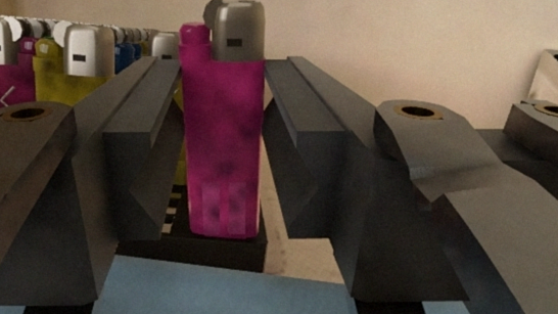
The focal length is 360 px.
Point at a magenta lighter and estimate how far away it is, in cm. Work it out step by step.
Location: (232, 91)
Endpoints: (183, 119), (263, 119)
Span in the image = 263 - 183 = 80 px
True span ≈ 2.3 cm
Depth = focal length × true span / span in the image = 360 × 2.3 / 80 = 10.3 cm
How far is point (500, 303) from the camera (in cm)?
2.1
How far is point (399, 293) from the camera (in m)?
0.054
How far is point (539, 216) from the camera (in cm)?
2.7
